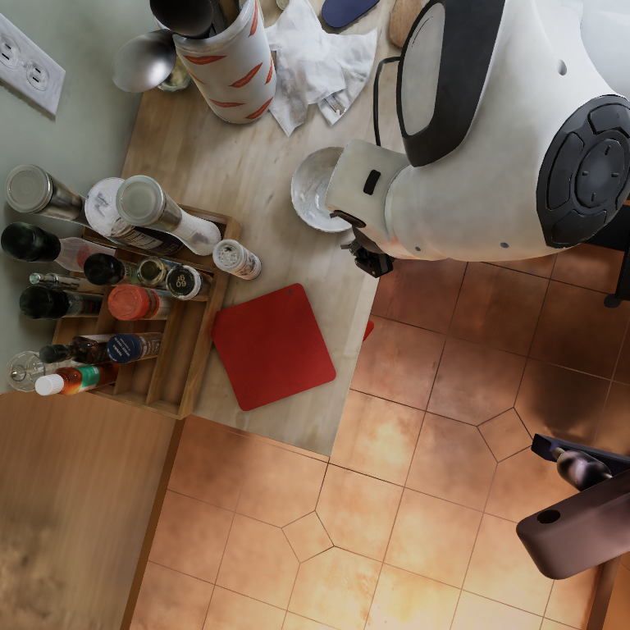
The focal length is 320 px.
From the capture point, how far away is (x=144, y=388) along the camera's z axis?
592mm

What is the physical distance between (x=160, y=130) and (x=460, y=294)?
1297mm

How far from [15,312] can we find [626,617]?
6.969ft

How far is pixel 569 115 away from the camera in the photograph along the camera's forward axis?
147 mm

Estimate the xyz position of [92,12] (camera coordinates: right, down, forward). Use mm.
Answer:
(-344, -467, 490)

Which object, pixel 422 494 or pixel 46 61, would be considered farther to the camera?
pixel 422 494

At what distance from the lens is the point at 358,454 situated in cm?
147.0

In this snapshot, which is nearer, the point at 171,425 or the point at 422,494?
the point at 422,494

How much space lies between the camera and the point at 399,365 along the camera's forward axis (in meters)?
1.460

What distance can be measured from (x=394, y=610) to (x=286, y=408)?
1520 millimetres

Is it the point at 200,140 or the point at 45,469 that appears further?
the point at 45,469

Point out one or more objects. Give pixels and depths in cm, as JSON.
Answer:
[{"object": "white salt canister", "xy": [226, 257], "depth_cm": 48.4}, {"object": "crumpled white sheet", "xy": [344, 70], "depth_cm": 55.8}, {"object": "red mat", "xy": [270, 363], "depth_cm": 58.1}, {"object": "black lidded jar", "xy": [41, 308], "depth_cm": 47.0}, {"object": "metal serving spoon", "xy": [129, 65], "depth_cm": 36.5}]

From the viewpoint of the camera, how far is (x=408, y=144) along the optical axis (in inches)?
8.67

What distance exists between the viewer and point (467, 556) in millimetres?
1424

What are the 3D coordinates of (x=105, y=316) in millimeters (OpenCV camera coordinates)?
(-378, 2, 572)

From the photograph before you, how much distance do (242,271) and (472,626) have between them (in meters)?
1.909

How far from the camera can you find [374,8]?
1.892ft

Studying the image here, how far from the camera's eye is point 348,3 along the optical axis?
0.576m
